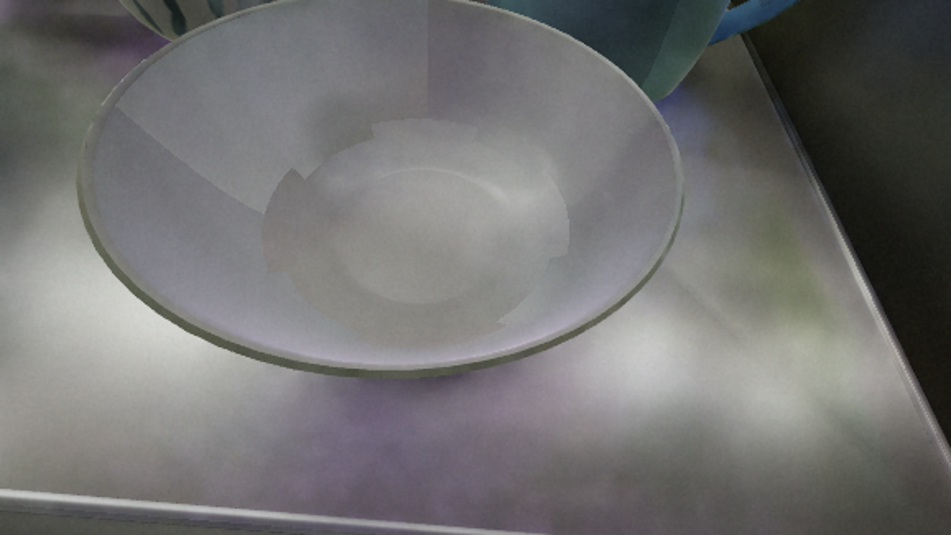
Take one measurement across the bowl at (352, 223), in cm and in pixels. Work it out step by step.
True size ≈ 14.3 cm
Opposite edges: (75, 185), (684, 185)
Size in the image = 684 - 75 = 609 px
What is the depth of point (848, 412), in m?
0.151
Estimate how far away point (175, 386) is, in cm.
11.5
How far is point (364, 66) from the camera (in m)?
0.158
